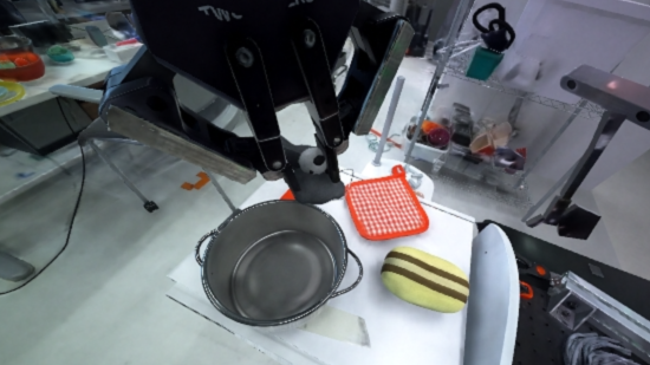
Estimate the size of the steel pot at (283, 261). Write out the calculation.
Actual size: about 12.2 cm
Edge pixels: (240, 211), (311, 319)
Size in the image = sqrt((311 - 240)^2 + (319 - 211)^2) = 129 px
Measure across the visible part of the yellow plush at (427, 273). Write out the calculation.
Actual size: about 5.2 cm
Edge pixels: (417, 305), (434, 255)
Size in the image = sqrt((434 - 417)^2 + (305 - 255)^2) = 53 px
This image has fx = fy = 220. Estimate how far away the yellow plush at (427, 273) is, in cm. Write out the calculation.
Depth = focal length * actual size / size in the image = 220 * 5.2 / 53 = 21.6 cm
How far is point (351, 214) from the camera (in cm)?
29.2
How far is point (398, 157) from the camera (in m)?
1.752
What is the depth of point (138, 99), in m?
0.079
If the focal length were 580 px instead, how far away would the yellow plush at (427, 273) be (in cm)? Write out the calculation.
Depth = focal length * actual size / size in the image = 580 * 5.2 / 53 = 56.9 cm
